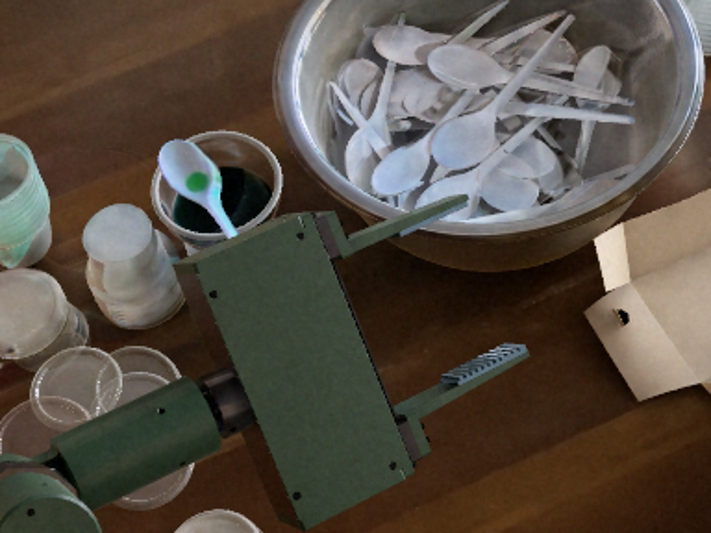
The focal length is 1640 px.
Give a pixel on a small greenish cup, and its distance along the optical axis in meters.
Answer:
(0, 167), 1.234 meters

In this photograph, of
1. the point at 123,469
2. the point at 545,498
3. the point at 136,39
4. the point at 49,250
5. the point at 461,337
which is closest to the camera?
the point at 123,469

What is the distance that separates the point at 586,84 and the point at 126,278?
382 millimetres

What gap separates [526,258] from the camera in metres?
1.158

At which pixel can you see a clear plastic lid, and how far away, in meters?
(69, 378), 1.206 meters

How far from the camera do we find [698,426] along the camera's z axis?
1134 millimetres

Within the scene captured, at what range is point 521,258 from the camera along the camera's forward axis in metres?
1.156

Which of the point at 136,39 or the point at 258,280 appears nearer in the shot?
the point at 258,280

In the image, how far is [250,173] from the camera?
120.7cm

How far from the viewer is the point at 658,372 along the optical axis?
115.5cm

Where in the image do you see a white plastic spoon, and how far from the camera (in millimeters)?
[528, 110], 1228 millimeters

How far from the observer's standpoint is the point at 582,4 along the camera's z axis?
1265 mm

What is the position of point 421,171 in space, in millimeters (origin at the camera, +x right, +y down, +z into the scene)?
(48, -70, 1204)

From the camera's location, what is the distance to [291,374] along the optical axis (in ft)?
2.834

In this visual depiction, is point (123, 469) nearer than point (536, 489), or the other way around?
point (123, 469)

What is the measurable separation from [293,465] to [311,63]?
1.434 ft

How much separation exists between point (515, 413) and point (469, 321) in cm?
8.3

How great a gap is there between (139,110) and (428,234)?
34.7cm

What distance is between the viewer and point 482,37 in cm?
128.7

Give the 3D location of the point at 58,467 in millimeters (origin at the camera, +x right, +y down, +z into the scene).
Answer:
(-151, 102, 830)
